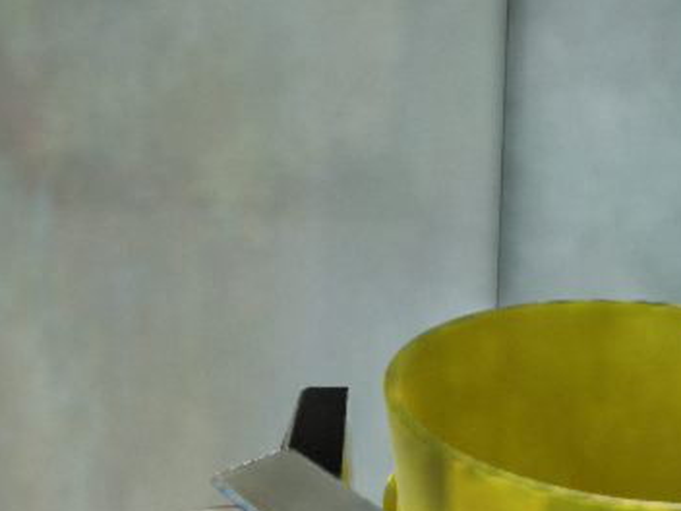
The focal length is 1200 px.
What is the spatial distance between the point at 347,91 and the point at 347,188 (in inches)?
0.89

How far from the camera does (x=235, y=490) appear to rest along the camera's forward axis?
0.350 ft

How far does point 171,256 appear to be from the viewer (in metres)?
0.219

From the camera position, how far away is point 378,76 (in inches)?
11.45

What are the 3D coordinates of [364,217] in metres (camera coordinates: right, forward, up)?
(0.006, 0.294, 0.009)

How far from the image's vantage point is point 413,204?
0.322m

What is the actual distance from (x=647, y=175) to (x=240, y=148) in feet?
0.572

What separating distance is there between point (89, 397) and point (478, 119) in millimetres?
191

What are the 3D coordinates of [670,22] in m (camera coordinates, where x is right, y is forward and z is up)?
(0.098, 0.352, 0.069)

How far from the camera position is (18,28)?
17.6 centimetres

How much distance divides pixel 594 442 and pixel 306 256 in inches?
3.26

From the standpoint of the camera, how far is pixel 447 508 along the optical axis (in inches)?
6.18

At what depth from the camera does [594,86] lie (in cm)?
36.7

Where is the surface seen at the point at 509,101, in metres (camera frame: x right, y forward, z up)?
(0.054, 0.381, 0.049)

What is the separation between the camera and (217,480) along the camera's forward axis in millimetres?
109

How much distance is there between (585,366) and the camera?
212 millimetres
